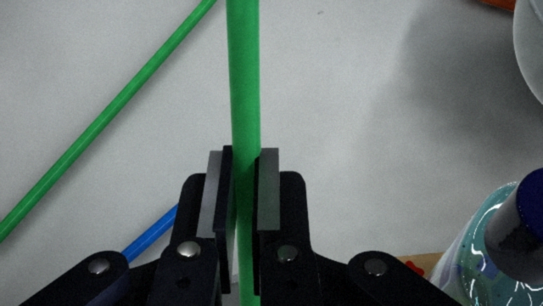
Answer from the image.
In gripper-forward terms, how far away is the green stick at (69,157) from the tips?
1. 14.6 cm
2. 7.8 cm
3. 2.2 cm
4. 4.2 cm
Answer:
1. 14.6 cm
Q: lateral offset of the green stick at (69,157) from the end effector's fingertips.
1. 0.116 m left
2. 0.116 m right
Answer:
1. 0.116 m left
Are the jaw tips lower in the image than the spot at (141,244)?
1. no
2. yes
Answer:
1. no
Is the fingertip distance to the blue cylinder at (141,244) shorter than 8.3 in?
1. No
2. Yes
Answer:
2. Yes
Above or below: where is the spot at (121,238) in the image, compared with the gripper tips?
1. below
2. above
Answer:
1. below
